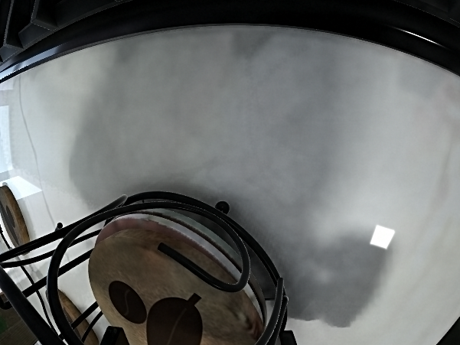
Prompt: Is the surface at [256, 150] higher or lower than the gripper's aim point in the wrist camera, and by what distance? (in cm) Positive means down.
Response: -8.2

Prompt: Point the gripper at the surface at [107, 77]: going by the camera picture, up or down?
Response: up

Prompt: From the camera, how far is the surface at [256, 150]? (in cm)
Response: 8.4

Prompt: How much farther forward along the tool axis is the brown coaster @ [20, 234] than the fingertips? (in cm)
Response: 11.5

